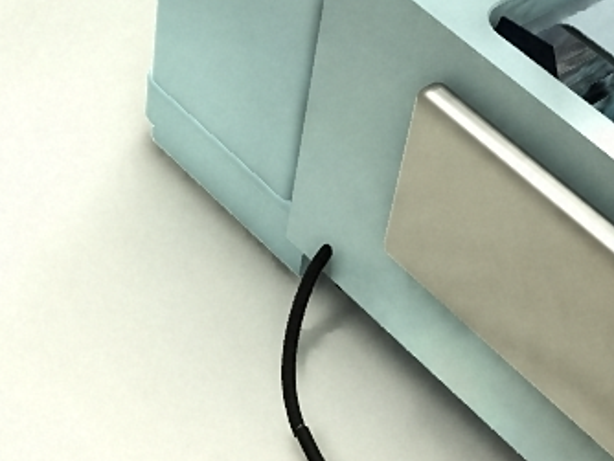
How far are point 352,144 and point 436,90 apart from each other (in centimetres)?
8.3

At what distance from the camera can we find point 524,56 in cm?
70.3

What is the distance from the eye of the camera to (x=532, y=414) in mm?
773

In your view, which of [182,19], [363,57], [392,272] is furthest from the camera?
[182,19]

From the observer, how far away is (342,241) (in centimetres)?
83.2

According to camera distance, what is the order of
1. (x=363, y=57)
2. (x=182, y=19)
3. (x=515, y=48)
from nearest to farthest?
(x=515, y=48), (x=363, y=57), (x=182, y=19)

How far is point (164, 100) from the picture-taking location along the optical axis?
907mm

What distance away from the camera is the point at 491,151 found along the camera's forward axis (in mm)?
700

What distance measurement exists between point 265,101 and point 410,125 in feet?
0.404

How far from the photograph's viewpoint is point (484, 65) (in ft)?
2.304

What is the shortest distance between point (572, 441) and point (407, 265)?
10.3 cm

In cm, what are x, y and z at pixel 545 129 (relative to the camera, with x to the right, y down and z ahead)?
(9.1, -3.9, 69.0)

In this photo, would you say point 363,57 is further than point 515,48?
Yes

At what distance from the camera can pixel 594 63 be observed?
850mm

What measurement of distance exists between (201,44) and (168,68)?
0.039 m

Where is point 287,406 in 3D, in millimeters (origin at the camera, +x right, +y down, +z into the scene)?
(-9, 83, 827)

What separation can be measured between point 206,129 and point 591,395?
0.267m

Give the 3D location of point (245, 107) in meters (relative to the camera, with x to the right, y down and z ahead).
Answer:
(-0.030, -0.059, 0.853)

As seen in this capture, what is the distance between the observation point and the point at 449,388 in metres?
0.814

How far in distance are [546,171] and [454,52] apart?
62mm

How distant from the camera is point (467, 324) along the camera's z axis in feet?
2.487

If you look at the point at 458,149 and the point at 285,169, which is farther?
the point at 285,169

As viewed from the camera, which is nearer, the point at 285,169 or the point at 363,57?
the point at 363,57
